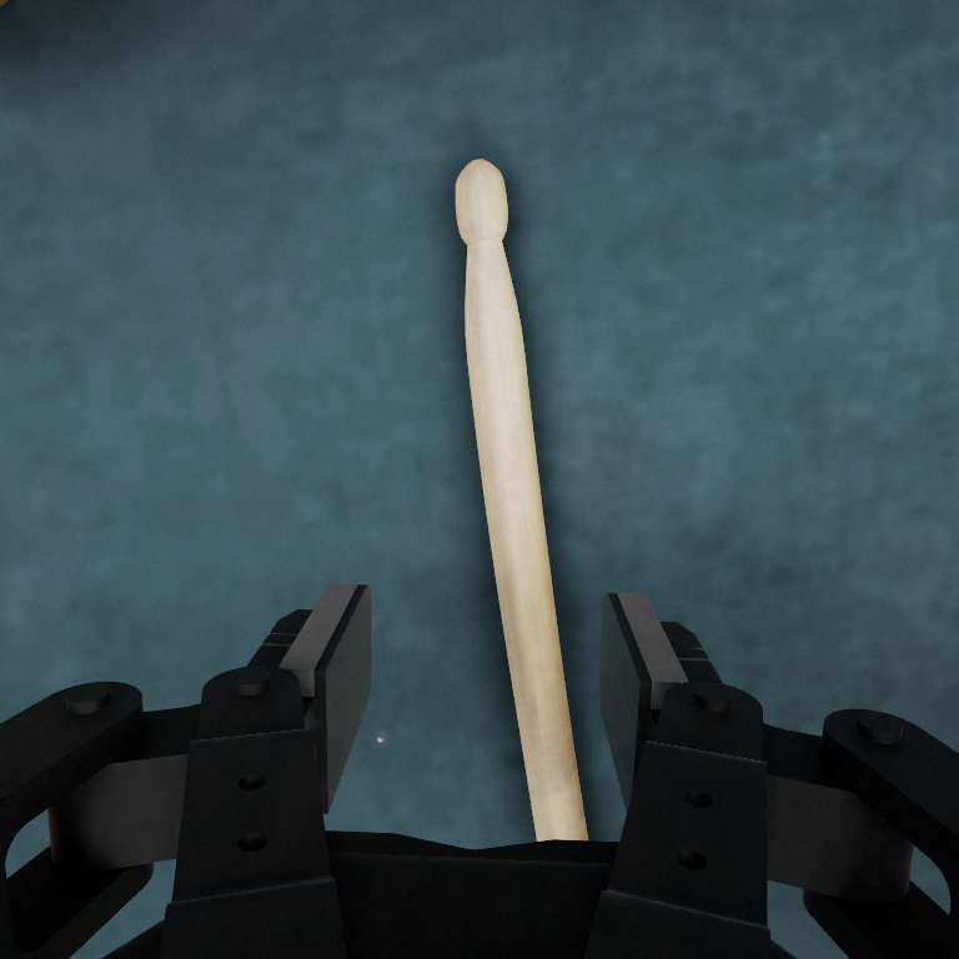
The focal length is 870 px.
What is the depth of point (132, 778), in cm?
10.3
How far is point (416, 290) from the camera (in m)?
0.23
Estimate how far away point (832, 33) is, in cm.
21.5
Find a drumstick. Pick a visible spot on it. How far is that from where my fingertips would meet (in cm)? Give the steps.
Where the fingertips would meet: pixel (485, 651), depth ~ 15.1 cm
Drumstick: pixel (508, 427), depth ~ 22.4 cm
Ahead = object depth - fingertip depth = 22.4 - 15.1 = 7.3 cm
Right of the fingertips ~ 0.7 cm
Down from the fingertips ~ -4.3 cm
Total distance = sqrt(ahead**2 + right**2 + down**2) = sqrt(7.3**2 + 0.7**2 + (-4.3)**2) = 8.5 cm
